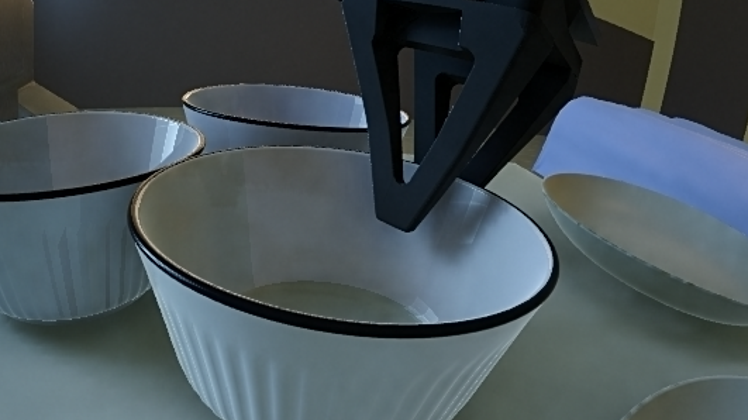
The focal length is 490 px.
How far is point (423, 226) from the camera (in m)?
0.171
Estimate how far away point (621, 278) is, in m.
0.217
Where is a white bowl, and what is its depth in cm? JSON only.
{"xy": [340, 326], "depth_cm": 7.9}
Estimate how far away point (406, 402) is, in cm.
9.7
